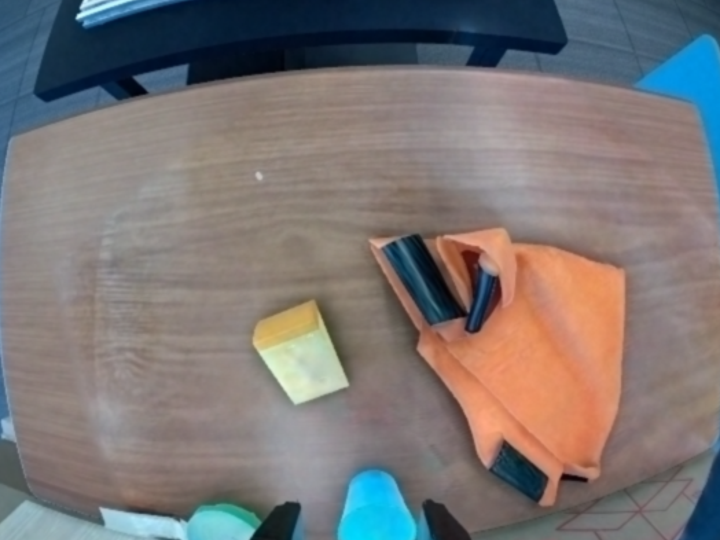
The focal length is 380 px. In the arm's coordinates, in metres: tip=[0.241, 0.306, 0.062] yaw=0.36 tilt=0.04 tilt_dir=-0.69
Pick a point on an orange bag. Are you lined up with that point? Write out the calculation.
Orange bag: at (477, 313)
Going straight down, the gripper lands at: (359, 453)
Error right in the image ≈ 0.063 m
Error up in the image ≈ 0.095 m
Image right, in the arm's axes = (cos(yaw), sin(yaw)) = (cos(0.36), sin(0.36)) = (0.936, 0.352)
Image up, in the arm's axes = (-sin(yaw), cos(yaw)) = (-0.352, 0.936)
Move = error right × image right + error up × image up = 0.063 × (0.936, 0.352) + 0.095 × (-0.352, 0.936) = (0.026, 0.111) m
Target = tip + move = (0.241, 0.306) + (0.026, 0.111) = (0.267, 0.417) m
Distance to move = √(0.026² + 0.111²) = 0.114 m
Lined up (within 0.02 m)? 0.114 ≥ 0.02, so no
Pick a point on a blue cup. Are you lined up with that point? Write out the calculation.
Blue cup: at (364, 517)
Going straight down, the gripper lands at: (359, 453)
Error right in the image ≈ 0.003 m
Error up in the image ≈ -0.042 m
Image right, in the arm's axes = (cos(yaw), sin(yaw)) = (cos(0.36), sin(0.36)) = (0.936, 0.352)
Image up, in the arm's axes = (-sin(yaw), cos(yaw)) = (-0.352, 0.936)
Move = error right × image right + error up × image up = 0.003 × (0.936, 0.352) + (-0.042) × (-0.352, 0.936) = (0.018, -0.038) m
Target = tip + move = (0.241, 0.306) + (0.018, -0.038) = (0.259, 0.268) m
Distance to move = √(0.018² + (-0.038)²) = 0.042 m
Lined up (within 0.02 m)? 0.042 ≥ 0.02, so no
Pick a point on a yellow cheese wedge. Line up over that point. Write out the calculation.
Yellow cheese wedge: at (302, 373)
Going straight down, the gripper lands at: (359, 453)
Error right in the image ≈ -0.034 m
Error up in the image ≈ 0.059 m
Image right, in the arm's axes = (cos(yaw), sin(yaw)) = (cos(0.36), sin(0.36)) = (0.936, 0.352)
Image up, in the arm's axes = (-sin(yaw), cos(yaw)) = (-0.352, 0.936)
Move = error right × image right + error up × image up = -0.034 × (0.936, 0.352) + 0.059 × (-0.352, 0.936) = (-0.053, 0.043) m
Target = tip + move = (0.241, 0.306) + (-0.053, 0.043) = (0.188, 0.349) m
Distance to move = √((-0.053)² + 0.043²) = 0.068 m
Lined up before the move (within 0.02 m)? 0.068 ≥ 0.02, so no
